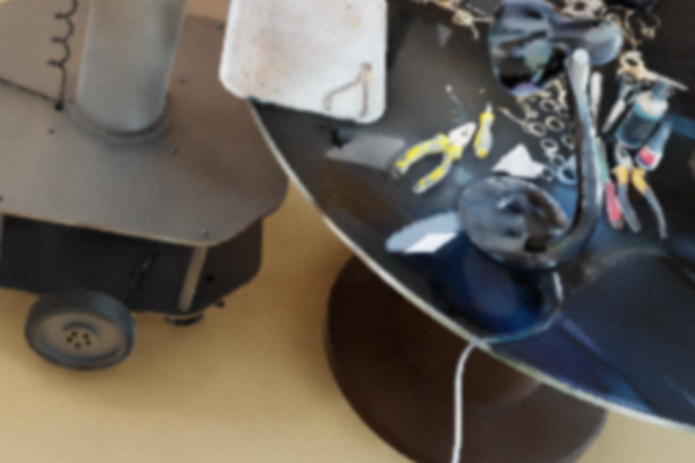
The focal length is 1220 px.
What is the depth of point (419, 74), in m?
1.784
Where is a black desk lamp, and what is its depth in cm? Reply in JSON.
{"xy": [517, 218], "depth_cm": 156.4}
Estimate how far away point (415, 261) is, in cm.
153.0
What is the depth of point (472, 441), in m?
2.229
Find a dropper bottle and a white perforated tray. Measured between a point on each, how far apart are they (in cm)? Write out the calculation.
Dropper bottle: pixel (640, 115), depth ≈ 171.7 cm
White perforated tray: pixel (281, 11), depth ≈ 182.1 cm
Offset across the image ≈ 52.3 cm
Depth offset = 182.1 - 171.7 = 10.4 cm
Straight-line distance = √(offset across the image² + depth offset²) = √(52.3² + 10.4²) = 53.3 cm
